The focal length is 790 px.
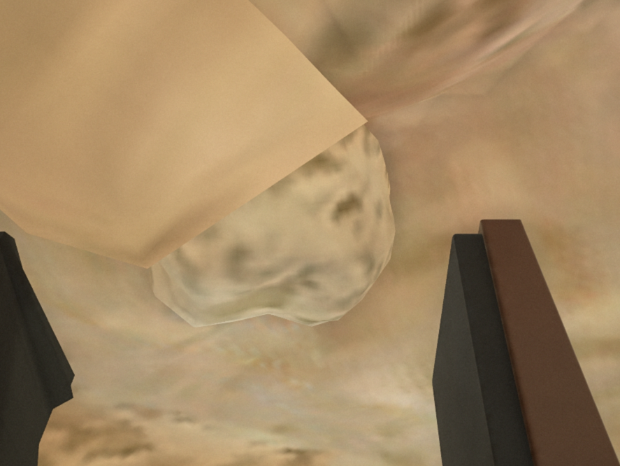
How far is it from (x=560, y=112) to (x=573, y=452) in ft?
0.175

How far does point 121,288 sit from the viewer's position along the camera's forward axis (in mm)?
118

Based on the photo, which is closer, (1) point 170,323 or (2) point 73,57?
(2) point 73,57

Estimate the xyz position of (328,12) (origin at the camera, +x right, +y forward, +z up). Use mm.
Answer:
(1, 64, 18)

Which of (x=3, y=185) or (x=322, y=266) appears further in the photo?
(x=322, y=266)

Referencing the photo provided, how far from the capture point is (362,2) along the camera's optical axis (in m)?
0.060

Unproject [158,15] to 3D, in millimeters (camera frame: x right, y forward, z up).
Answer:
(-4, 23, 6)

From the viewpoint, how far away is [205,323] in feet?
0.323

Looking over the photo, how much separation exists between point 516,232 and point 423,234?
3.9 cm

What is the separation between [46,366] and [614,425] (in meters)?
0.098

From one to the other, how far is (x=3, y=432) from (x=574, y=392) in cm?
5.6

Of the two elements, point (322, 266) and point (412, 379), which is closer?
point (322, 266)

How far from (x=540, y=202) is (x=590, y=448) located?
54mm

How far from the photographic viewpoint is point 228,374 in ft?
0.447

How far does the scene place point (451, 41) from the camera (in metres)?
0.067

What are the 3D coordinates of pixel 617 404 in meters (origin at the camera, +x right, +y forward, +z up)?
(0.054, 0.136, -0.030)

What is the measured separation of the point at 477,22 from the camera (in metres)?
0.065

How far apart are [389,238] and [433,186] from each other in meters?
0.019

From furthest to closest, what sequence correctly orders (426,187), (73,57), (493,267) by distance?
(426,187)
(493,267)
(73,57)

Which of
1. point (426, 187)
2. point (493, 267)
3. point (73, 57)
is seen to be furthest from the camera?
point (426, 187)

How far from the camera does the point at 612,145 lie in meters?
0.103

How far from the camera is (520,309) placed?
0.238ft

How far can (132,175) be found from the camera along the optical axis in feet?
0.080
